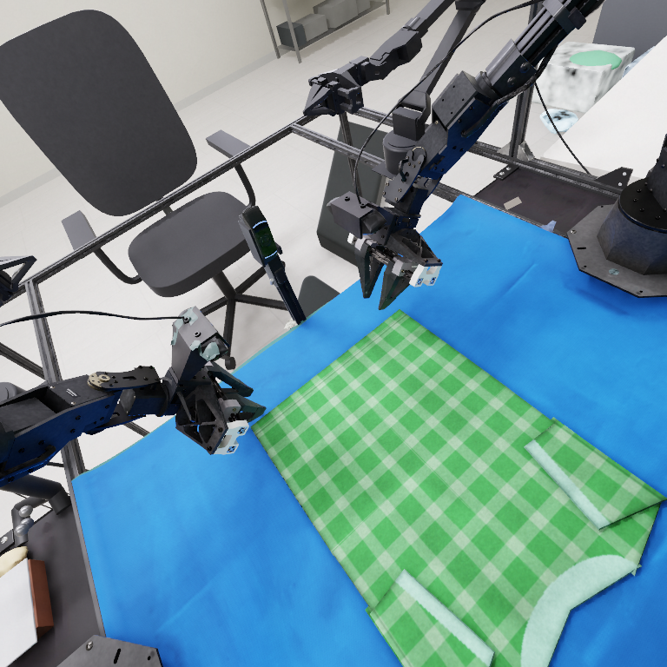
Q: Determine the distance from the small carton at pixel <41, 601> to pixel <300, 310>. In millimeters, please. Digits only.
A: 536
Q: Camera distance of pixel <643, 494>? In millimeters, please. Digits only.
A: 405
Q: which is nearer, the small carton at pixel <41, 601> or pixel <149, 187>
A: small carton at pixel <41, 601>
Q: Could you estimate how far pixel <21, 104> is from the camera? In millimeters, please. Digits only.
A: 1140
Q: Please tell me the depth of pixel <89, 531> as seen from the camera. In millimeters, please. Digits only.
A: 516
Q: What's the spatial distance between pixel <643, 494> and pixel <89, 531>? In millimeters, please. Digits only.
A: 699
